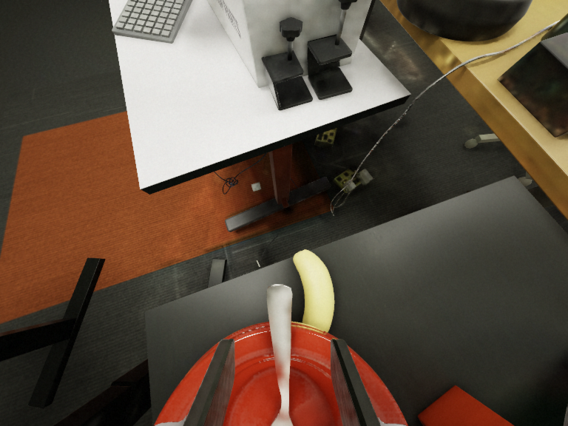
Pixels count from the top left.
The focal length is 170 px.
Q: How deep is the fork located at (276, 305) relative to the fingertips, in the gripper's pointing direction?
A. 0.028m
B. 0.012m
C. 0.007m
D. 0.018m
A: A
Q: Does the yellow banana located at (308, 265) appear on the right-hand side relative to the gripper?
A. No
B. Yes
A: B
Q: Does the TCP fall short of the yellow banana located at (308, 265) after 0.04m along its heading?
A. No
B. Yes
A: B
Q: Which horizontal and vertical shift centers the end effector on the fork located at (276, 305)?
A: left: 0.004m, up: 0.005m
